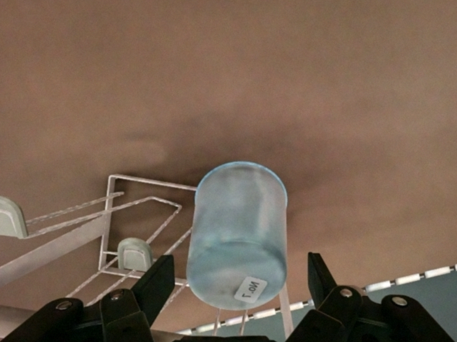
Q: In the end effector frame, what up/down move lines me up with the spot at pixel column 181, row 312 (centimeters)? Roughly is fine. Leave out the unit. Use signs: + is down.
A: 15
Q: What lateral offset separates the light blue cup seen at column 256, row 220 from the gripper's fingertips (centimeters)? Roughly is fine. Leave out the unit. Use signs: + is right.
A: 1
Q: How far must you still advance to be level with the spot at pixel column 86, row 262 (centimeters)? Roughly is fine. Leave out the unit.
A: 15
Q: How far across, left or right, is the spot at pixel column 60, row 275 from the jaws (centimeters)? Roughly is fine. Leave out the unit. Positive means right.
A: -26
Q: I need to line up with the spot at pixel column 181, row 312. How far sideways (centimeters)? Roughly is fine. Leave out the unit. Count right as positive.
A: -10
Q: To grab the spot at pixel column 86, row 262, do I steer left or right?
A: left
Q: Would a 30 cm advance of the TCP along its approach vector fall short of the spot at pixel column 60, row 275? Return a boolean.
A: False
